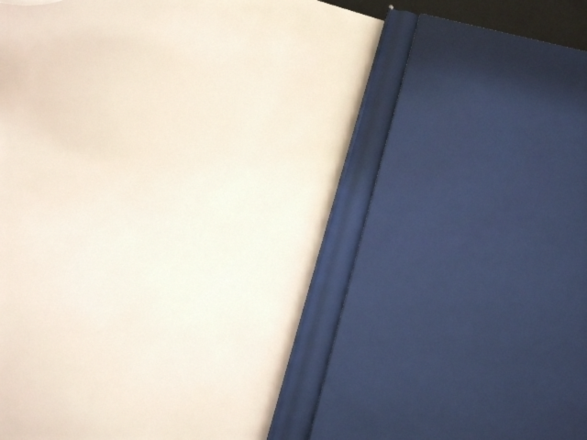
What is the distance between the camera and point (494,227)?
a. 1008 mm b. 1879 mm c. 290 mm d. 541 mm
Answer: d
Taking point (197,349) as the closer one, how much farther is point (495,86)?
a. 84 mm b. 43 mm c. 22 mm d. 163 mm
Answer: a
Compute the depth of point (556,103) in camera coordinates.
a. 311 mm b. 581 mm
Answer: b
Estimate how far from the lens point (333,367) is.
a. 498 mm b. 172 mm c. 293 mm
Answer: a
camera to point (9,170) distance pls
a. 529 mm b. 864 mm
Answer: a
Can you estimate how far point (197,349) is from point (494,227)?
a. 50 mm b. 106 mm c. 73 mm d. 155 mm
Answer: b
